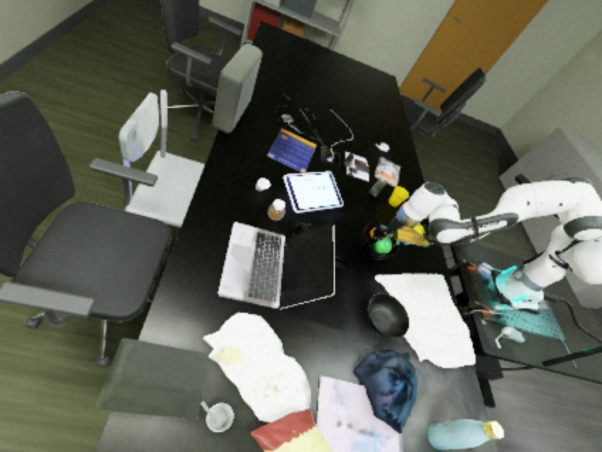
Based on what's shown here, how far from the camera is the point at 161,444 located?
771 millimetres

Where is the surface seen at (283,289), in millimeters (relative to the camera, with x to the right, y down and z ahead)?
(-65, 227, 1131)

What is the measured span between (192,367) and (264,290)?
0.334 meters

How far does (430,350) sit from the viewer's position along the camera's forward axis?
1.207 meters

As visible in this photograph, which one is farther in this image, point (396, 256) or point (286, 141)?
point (286, 141)

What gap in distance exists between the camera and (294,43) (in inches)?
95.64

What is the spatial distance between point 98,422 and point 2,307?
69.8 cm

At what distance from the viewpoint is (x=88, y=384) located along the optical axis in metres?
1.359

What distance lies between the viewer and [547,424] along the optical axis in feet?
6.879

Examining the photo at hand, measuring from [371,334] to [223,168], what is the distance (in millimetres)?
921

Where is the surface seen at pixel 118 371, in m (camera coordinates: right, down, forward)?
(-0.478, 0.381, 0.809)

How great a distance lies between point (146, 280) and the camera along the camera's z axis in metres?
1.244

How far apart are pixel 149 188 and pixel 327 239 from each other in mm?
946

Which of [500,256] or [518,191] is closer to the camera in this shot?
[518,191]

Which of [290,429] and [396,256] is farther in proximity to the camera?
[396,256]

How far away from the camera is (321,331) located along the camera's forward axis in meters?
1.102

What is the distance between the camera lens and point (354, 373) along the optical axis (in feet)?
3.412
